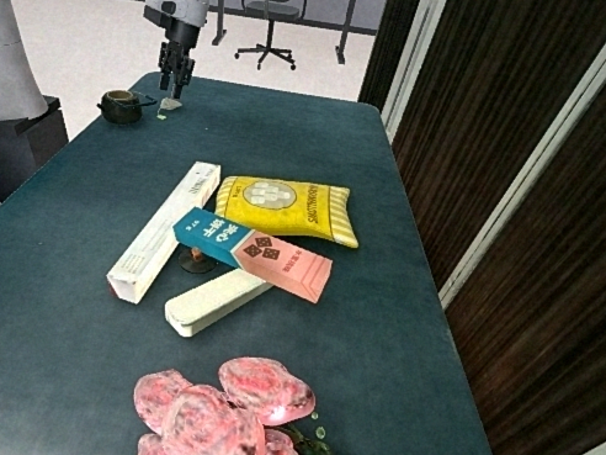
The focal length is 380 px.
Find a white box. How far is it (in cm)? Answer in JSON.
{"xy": [189, 318], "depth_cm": 46.1}
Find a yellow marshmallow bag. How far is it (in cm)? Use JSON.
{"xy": [275, 209], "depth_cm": 62.3}
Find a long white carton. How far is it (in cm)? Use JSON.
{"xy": [206, 178], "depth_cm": 67.2}
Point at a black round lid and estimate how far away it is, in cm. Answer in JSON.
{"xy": [191, 259], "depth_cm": 55.4}
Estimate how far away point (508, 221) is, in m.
0.841
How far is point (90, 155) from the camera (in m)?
0.757
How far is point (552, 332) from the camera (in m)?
0.686
